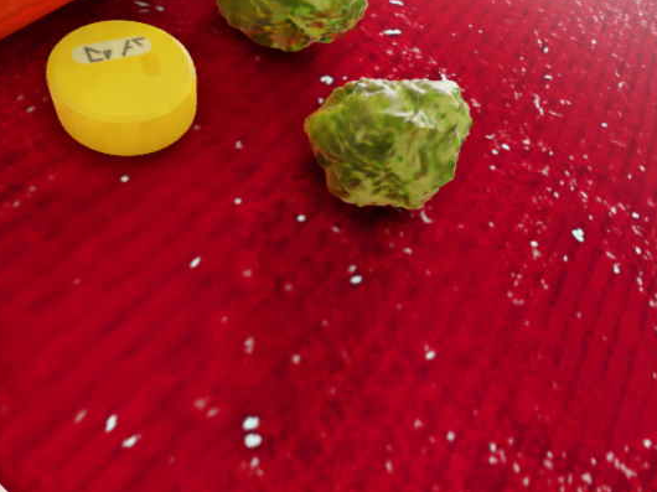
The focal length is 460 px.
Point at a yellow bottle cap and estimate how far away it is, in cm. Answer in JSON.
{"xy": [130, 65], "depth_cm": 10.3}
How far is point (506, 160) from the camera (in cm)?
13.7
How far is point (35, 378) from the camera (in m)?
0.081
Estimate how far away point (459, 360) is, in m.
0.103
